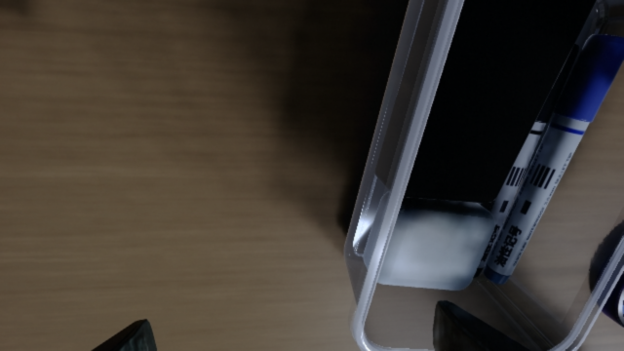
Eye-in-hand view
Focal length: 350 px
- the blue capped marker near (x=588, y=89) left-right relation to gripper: right
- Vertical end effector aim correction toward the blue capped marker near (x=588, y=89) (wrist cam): up
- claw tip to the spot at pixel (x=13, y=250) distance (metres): 0.188
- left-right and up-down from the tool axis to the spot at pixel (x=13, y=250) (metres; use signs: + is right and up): [-0.154, -0.035]
